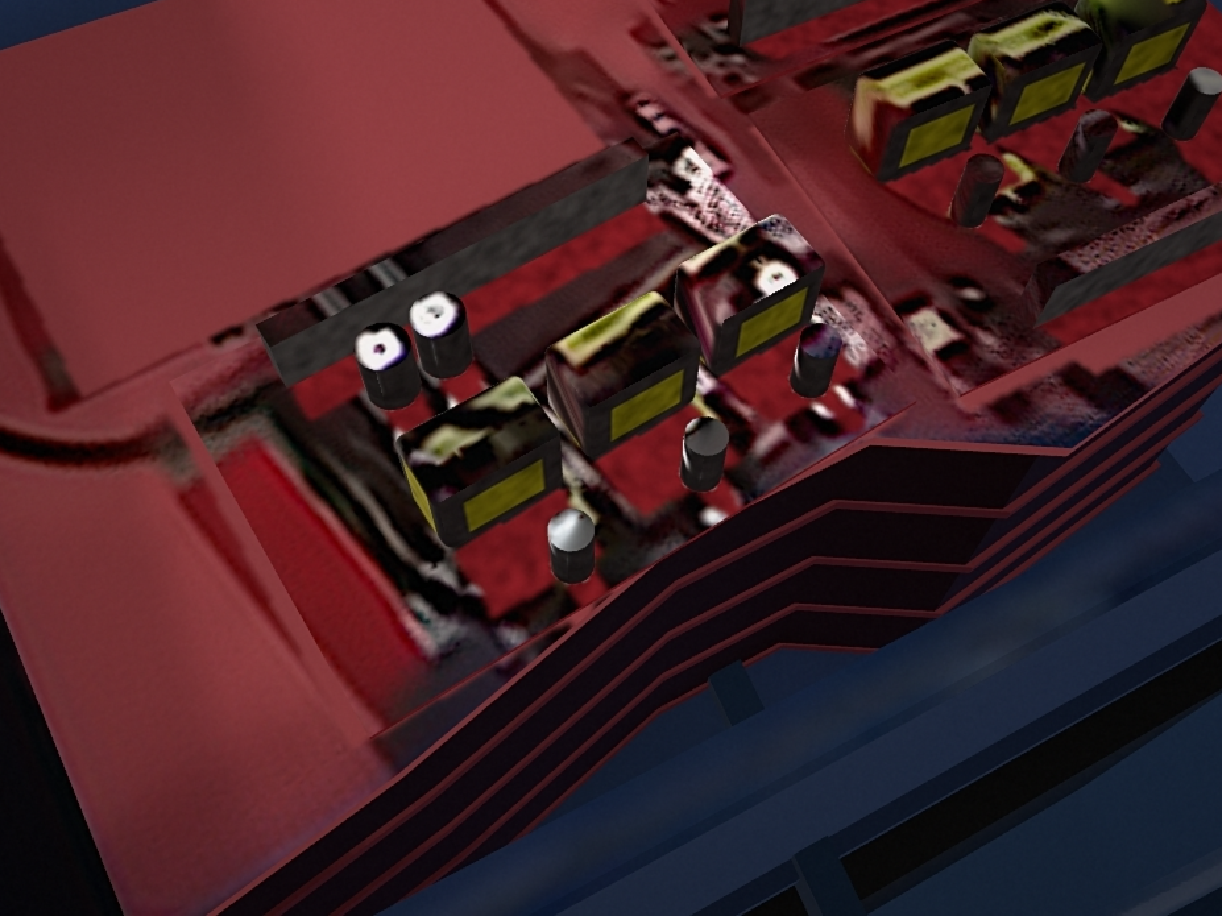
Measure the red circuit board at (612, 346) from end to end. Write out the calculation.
Actual size ≈ 17.3 cm
Edge pixels: (268, 559), (798, 232)
Size in pixels = √((798 - 268)² + (559 - 232)²) = 623 px
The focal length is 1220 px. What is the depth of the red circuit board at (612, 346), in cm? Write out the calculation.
Distance from the camera = focal length · actual size / size in pixels = 1220 · 17.3 / 623 = 33.9 cm
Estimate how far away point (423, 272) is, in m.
0.352
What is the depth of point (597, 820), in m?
0.233
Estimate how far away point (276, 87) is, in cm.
41.7
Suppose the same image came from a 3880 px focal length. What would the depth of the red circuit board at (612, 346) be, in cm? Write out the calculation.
Distance from the camera = focal length · actual size / size in pixels = 3880 · 17.3 / 623 = 107.7 cm
